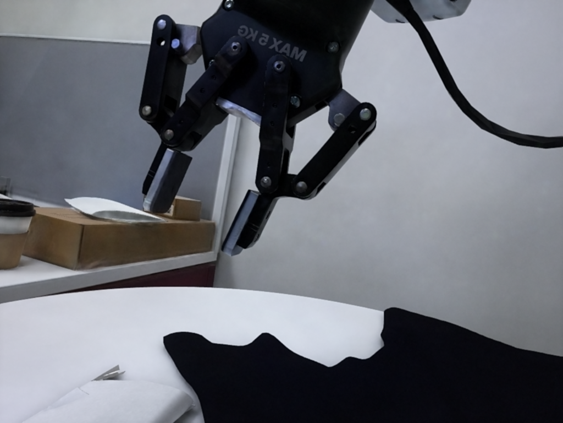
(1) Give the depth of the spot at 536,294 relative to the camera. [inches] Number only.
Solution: 35
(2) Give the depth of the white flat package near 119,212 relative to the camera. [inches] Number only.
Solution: 37
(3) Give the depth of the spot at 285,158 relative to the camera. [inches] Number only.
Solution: 9
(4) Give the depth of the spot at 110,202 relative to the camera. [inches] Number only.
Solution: 37
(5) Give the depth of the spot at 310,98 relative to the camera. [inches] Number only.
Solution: 8
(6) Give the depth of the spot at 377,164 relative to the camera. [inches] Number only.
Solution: 40
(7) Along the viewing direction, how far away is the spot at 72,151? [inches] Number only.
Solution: 51
